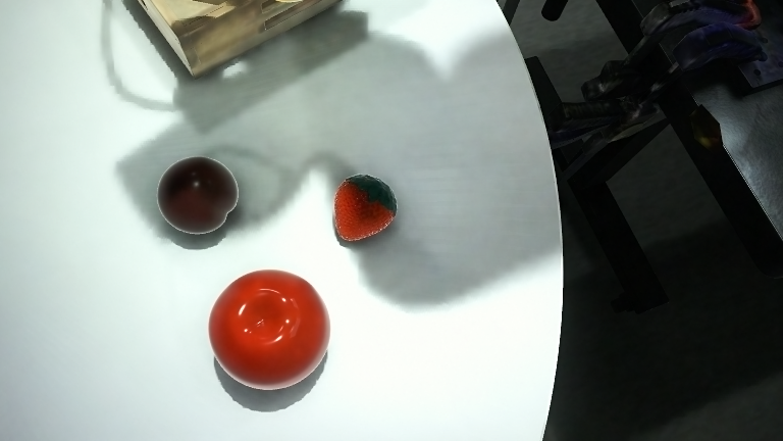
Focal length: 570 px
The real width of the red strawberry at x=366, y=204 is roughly 44 millimetres.
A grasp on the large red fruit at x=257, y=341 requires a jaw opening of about 71 millimetres.
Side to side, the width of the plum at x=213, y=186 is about 53 millimetres.
